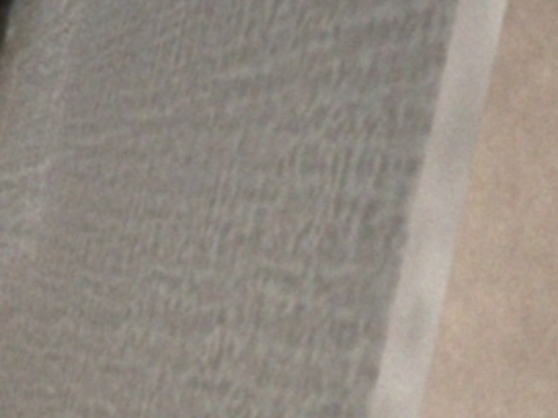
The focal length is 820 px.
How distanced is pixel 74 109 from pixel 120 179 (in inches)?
2.02

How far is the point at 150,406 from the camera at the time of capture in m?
0.146

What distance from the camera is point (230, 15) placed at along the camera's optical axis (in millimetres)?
165

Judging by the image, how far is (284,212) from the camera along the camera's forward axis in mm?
130

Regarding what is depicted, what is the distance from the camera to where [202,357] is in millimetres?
137

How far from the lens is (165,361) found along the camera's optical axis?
0.147m

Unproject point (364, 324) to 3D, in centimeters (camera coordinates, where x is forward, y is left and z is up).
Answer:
(10.8, -1.1, -1.5)

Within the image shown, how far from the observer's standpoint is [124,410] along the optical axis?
0.154 metres

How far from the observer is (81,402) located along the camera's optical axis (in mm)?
172

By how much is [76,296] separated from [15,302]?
4.7cm

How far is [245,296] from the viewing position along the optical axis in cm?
13.2

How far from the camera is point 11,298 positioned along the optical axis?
0.233m

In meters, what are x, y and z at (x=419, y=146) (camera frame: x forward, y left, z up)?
(0.110, -0.017, 0.008)

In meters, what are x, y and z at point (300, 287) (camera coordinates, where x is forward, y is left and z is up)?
(0.121, -0.003, -0.012)
